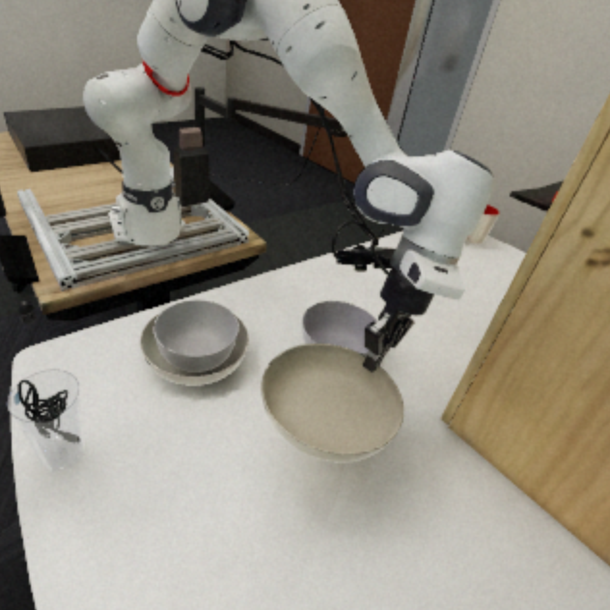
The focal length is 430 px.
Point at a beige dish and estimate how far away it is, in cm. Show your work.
Position in the image: (334, 425)
Edges: (263, 403), (402, 403)
Size in pixels = 402 - 263 = 139 px
Physical size ≈ 21.5 cm
Depth = focal length · physical size / size in pixels = 430 · 21.5 / 139 = 66.5 cm
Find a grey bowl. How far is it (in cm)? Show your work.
Position in the image: (188, 346)
Edges: (154, 335), (236, 335)
Size in pixels = 236 - 154 = 82 px
Physical size ≈ 16.7 cm
Depth = focal length · physical size / size in pixels = 430 · 16.7 / 82 = 87.6 cm
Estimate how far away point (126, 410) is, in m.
0.780
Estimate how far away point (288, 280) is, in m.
1.151
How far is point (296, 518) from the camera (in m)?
0.649
